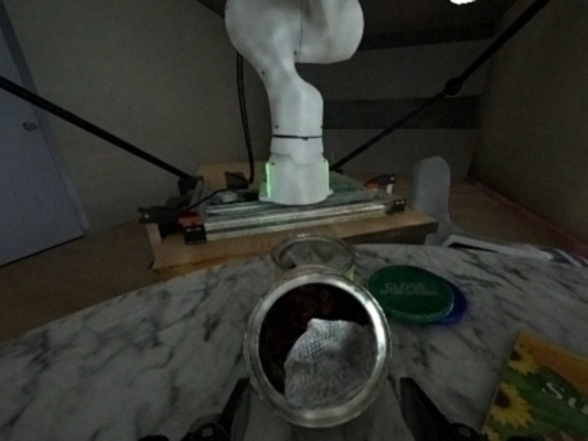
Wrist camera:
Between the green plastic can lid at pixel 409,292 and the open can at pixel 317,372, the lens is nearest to the open can.
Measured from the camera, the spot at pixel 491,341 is 8 in away.
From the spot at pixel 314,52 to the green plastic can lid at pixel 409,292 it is 17 in.
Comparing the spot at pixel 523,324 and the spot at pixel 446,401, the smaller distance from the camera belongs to the spot at pixel 446,401.
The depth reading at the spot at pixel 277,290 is 5 in.
